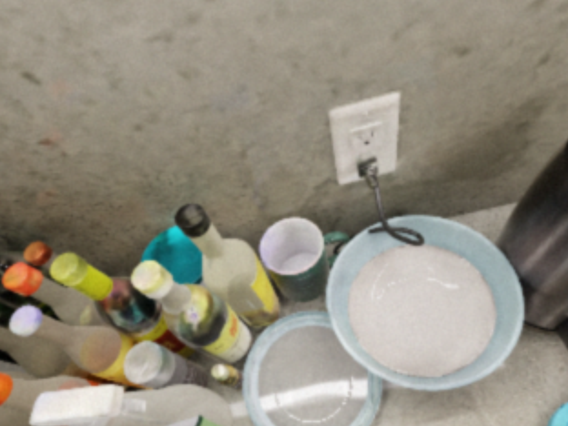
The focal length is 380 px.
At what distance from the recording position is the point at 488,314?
1.463 ft

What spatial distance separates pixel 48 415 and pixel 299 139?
13.31 inches

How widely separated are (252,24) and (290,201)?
0.760ft

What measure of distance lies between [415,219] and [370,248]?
0.231 ft

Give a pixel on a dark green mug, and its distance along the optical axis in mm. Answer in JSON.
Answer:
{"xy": [297, 273], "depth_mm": 476}

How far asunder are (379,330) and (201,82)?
0.367m

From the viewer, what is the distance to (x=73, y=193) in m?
0.444

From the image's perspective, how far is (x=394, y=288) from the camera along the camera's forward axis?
518 millimetres

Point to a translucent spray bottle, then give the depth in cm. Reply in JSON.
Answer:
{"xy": [202, 423], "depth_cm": 39.7}

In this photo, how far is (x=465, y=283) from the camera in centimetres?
48.6

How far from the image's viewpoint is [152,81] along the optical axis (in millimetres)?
348

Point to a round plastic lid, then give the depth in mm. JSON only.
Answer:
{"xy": [290, 401], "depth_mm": 477}

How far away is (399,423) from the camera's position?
44.0cm

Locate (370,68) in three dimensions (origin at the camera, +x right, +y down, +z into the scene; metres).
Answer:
(0.081, -0.127, 0.366)

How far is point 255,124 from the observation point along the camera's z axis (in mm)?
400

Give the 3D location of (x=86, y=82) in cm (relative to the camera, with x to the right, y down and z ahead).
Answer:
(-16.8, -10.6, 34.2)

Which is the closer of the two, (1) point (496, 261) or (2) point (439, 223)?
(1) point (496, 261)

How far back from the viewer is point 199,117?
1.260ft
